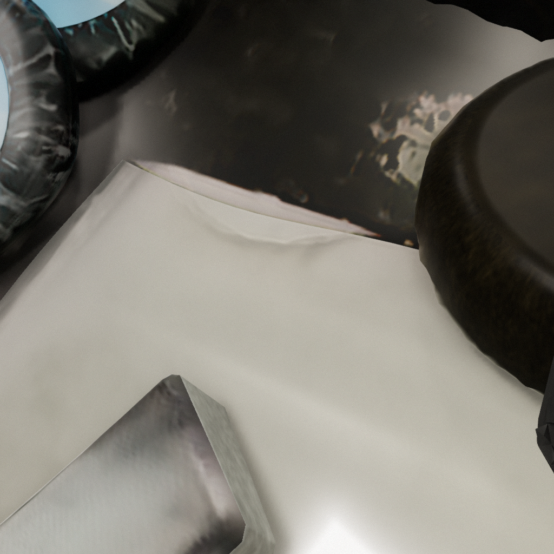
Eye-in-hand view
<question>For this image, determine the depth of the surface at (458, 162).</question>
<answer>266 mm.</answer>
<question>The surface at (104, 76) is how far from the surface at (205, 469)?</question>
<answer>307 mm.</answer>
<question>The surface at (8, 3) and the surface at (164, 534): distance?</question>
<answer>321 mm.</answer>
